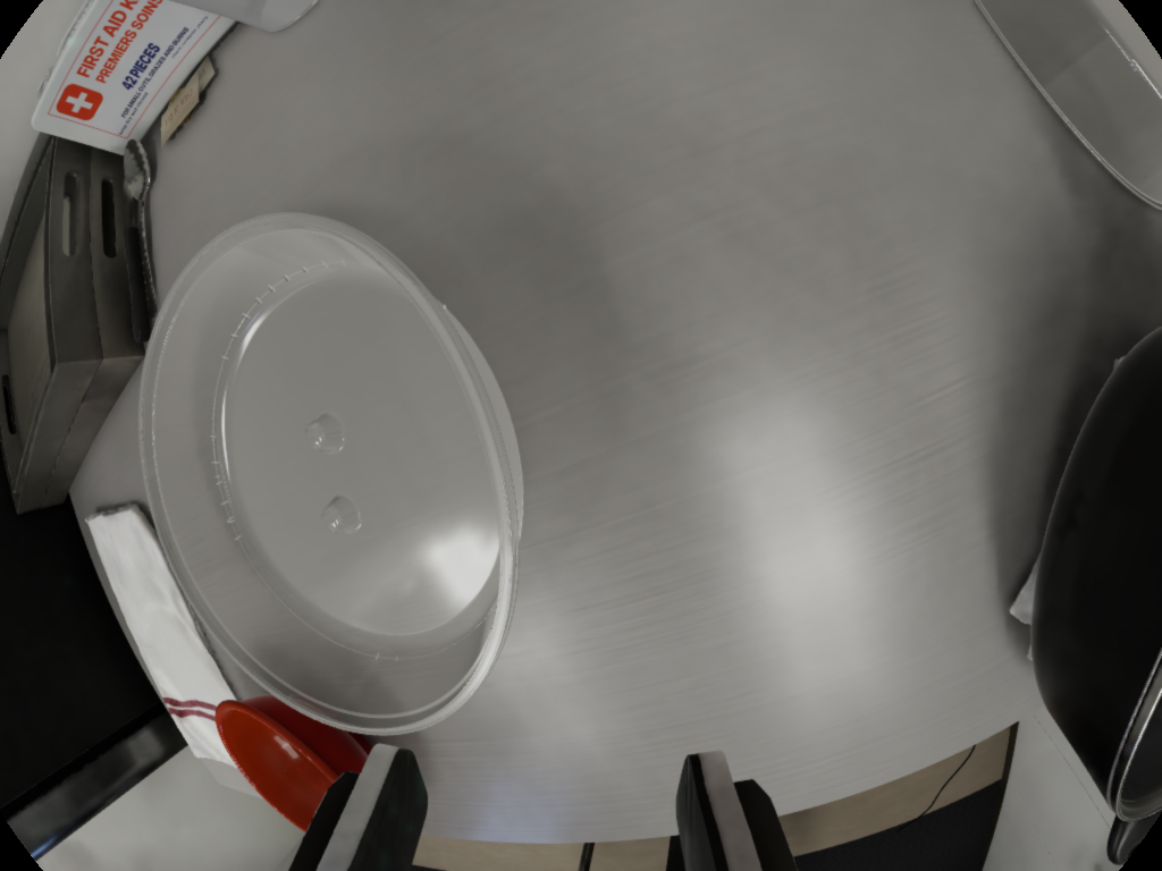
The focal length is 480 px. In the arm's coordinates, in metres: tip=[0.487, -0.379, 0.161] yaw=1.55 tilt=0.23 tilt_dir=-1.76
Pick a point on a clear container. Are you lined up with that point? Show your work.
Clear container: at (356, 582)
Going straight down, the gripper lands at: (635, 526)
Gap right in the picture: about -0.159 m
Gap up in the picture: about -0.051 m
Picture right, in the arm's axes = (cos(yaw), sin(yaw)) = (cos(1.55), sin(1.55)) = (0.021, 1.000)
Picture up, in the arm's axes = (-sin(yaw), cos(yaw)) = (-1.000, 0.021)
Move = gap right * picture right + gap up * picture up = -0.159 * (0.021, 1.000) + (-0.051) * (-1.000, 0.021) = (0.048, -0.160) m
Target = tip + move = (0.487, -0.379) + (0.048, -0.160) = (0.535, -0.539) m
Distance to move = sqrt(0.048^2 + (-0.160)^2) = 0.167 m
Lined up (within 0.02 m)? 0.167 >= 0.02, so no
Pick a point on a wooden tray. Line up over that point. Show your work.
Wooden tray: at (65, 315)
Going straight down, the gripper lands at: (635, 526)
Gap right in the picture: about -0.418 m
Gap up in the picture: about 0.132 m
Picture right, in the arm's axes = (cos(yaw), sin(yaw)) = (cos(1.55), sin(1.55)) = (0.021, 1.000)
Picture up, in the arm's axes = (-sin(yaw), cos(yaw)) = (-1.000, 0.021)
Move = gap right * picture right + gap up * picture up = -0.418 * (0.021, 1.000) + 0.132 * (-1.000, 0.021) = (-0.141, -0.415) m
Target = tip + move = (0.487, -0.379) + (-0.141, -0.415) = (0.346, -0.794) m
Distance to move = sqrt((-0.141)^2 + (-0.415)^2) = 0.438 m
Lined up before the move (within 0.02 m)? 0.438 >= 0.02, so no
